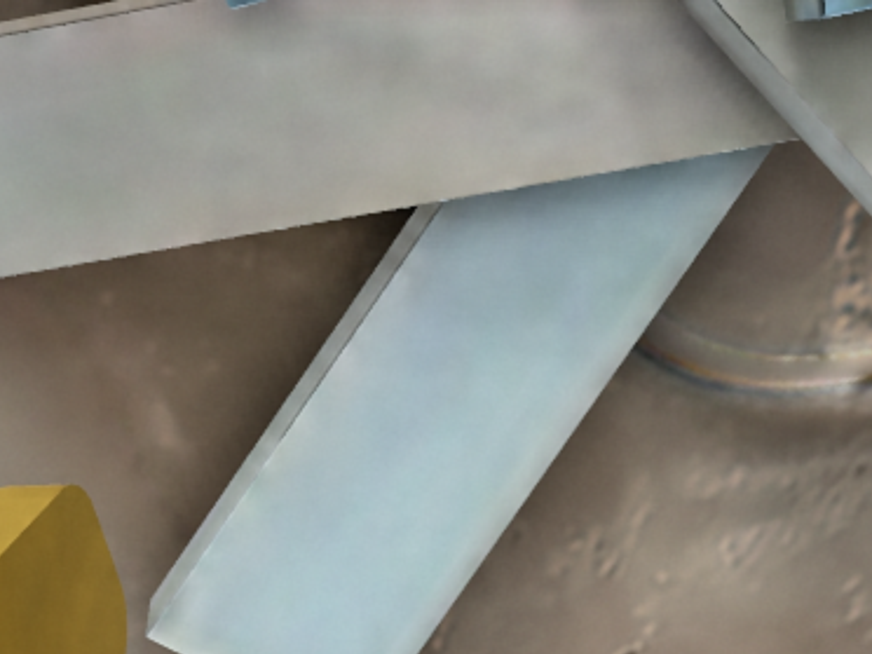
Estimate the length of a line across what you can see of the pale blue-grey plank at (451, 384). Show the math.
Physical size ≈ 5.1 cm
Endpoints: (347, 311), (555, 456)
Size in pixels = sqrt((555 - 347)^2 + (456 - 311)^2) = 254 px
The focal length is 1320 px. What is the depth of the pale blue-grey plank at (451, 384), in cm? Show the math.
Depth = focal length * physical size / size in pixels = 1320 * 5.1 / 254 = 26.5 cm
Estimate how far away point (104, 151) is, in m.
0.209
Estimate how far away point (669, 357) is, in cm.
29.2
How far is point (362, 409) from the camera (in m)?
0.256
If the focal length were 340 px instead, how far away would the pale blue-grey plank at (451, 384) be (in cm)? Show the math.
Depth = focal length * physical size / size in pixels = 340 * 5.1 / 254 = 6.8 cm
